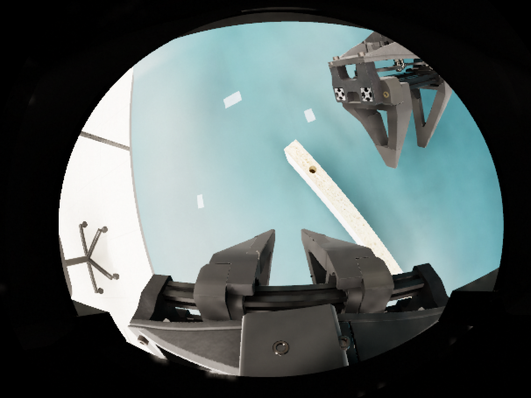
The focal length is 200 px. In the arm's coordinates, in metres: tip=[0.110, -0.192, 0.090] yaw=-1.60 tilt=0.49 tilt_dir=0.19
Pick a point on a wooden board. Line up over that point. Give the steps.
Wooden board: at (345, 209)
Going straight down, the gripper lands at: (293, 223)
Error right in the image ≈ 0.055 m
Error up in the image ≈ 0.017 m
Image right, in the arm's axes = (cos(yaw), sin(yaw)) = (cos(-1.60), sin(-1.60)) = (-0.029, -1.000)
Image up, in the arm's axes = (-sin(yaw), cos(yaw)) = (1.000, -0.029)
Move = error right · image right + error up · image up = 0.055 · (-0.029, -1.000) + 0.017 · (1.000, -0.029) = (0.015, -0.055) m
Goal = tip + move = (0.110, -0.192) + (0.015, -0.055) = (0.125, -0.247) m
Distance to move = √(0.015² + (-0.055)²) = 0.057 m
Lined up before moving (within 0.02 m)? 0.057 ≥ 0.02, so no
